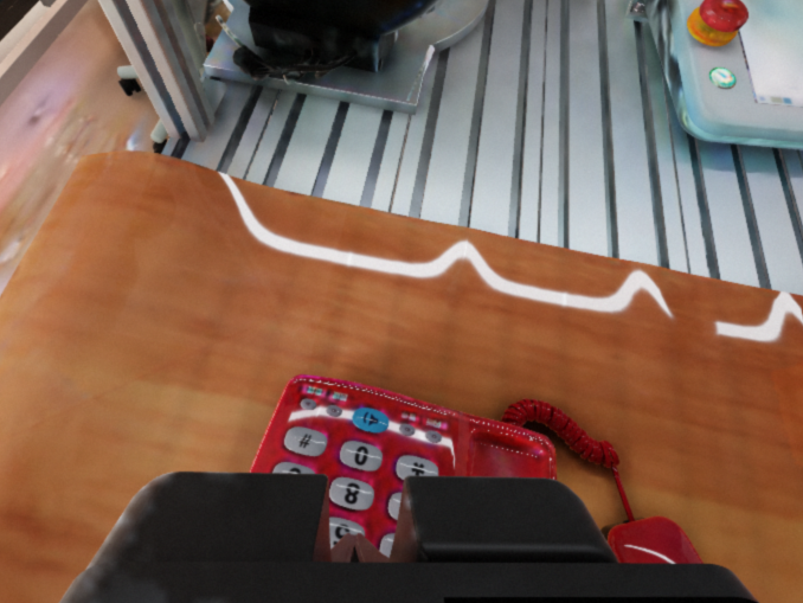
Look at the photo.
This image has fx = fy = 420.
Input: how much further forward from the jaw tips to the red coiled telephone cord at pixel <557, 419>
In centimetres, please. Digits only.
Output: 11.0
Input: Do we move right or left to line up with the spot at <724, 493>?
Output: right
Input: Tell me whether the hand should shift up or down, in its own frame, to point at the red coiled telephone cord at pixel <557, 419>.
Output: down
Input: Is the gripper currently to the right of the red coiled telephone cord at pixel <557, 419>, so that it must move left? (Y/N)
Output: N
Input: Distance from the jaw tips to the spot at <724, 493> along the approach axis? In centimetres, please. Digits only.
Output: 9.1
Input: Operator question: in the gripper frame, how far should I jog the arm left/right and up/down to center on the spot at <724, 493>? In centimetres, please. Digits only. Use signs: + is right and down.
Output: 22.8, 7.9
